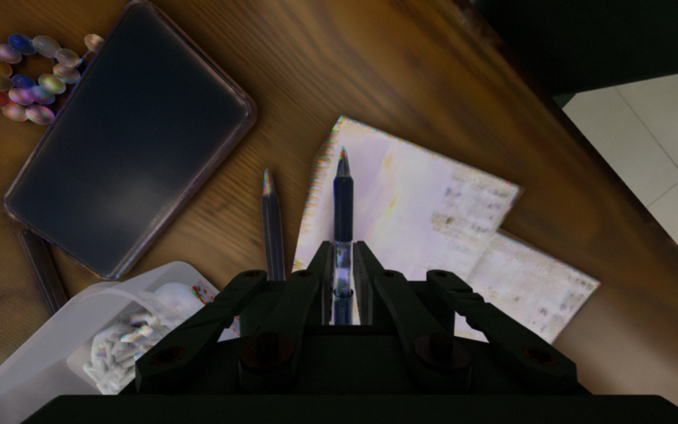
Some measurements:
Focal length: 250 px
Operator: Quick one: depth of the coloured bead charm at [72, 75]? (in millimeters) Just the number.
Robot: 147
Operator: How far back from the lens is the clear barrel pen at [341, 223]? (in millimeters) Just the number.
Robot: 159
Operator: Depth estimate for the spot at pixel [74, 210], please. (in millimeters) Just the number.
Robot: 166
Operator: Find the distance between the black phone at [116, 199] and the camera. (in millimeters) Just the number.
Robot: 164
